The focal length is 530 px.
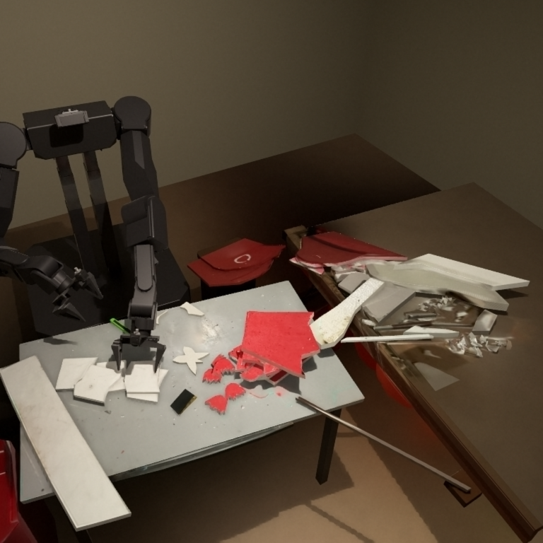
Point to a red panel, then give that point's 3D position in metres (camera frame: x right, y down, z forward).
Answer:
[223,278], at (-0.182, 0.026, 2.022)

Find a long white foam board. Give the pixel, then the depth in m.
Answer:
(21, 377), 1.491 m

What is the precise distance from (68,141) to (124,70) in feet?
3.803

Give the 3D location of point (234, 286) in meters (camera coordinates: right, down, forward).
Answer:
(-0.151, 0.062, 2.152)

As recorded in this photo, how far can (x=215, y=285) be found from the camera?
200.5 cm

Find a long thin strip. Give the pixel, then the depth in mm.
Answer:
(338, 419), 1415 mm

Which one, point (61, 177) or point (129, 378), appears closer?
point (129, 378)

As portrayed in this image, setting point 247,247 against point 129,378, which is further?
point 247,247

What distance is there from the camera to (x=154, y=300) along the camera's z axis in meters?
1.526

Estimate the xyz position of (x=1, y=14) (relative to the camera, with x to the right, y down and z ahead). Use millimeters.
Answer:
(-1149, -1095, 2261)

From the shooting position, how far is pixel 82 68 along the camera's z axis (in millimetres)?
2560

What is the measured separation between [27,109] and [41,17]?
428 mm

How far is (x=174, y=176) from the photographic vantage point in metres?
3.200

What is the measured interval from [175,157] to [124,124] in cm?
143.6

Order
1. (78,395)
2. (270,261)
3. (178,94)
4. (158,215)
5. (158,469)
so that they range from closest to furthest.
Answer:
(158,469), (78,395), (158,215), (270,261), (178,94)

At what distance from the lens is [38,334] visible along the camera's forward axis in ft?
6.545

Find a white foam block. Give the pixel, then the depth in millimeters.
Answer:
(138,373), 1507 millimeters

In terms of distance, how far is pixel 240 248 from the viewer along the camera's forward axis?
2.134m

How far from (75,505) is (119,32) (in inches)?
85.28

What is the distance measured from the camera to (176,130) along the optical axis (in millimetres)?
3026

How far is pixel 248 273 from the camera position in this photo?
2.045 metres
